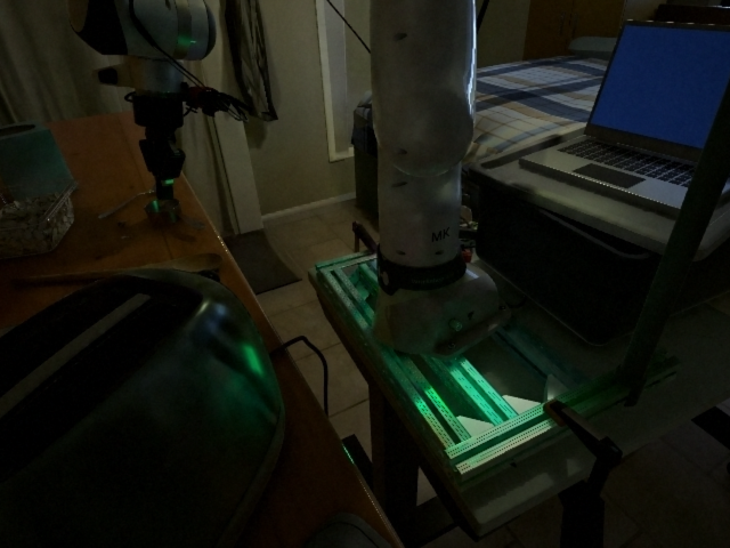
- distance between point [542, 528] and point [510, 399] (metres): 0.850
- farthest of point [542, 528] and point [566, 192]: point [542, 528]
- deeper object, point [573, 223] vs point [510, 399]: point [573, 223]
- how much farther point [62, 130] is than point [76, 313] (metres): 1.041
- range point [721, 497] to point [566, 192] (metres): 1.157
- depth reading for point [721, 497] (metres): 1.239
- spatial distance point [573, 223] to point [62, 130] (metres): 1.463
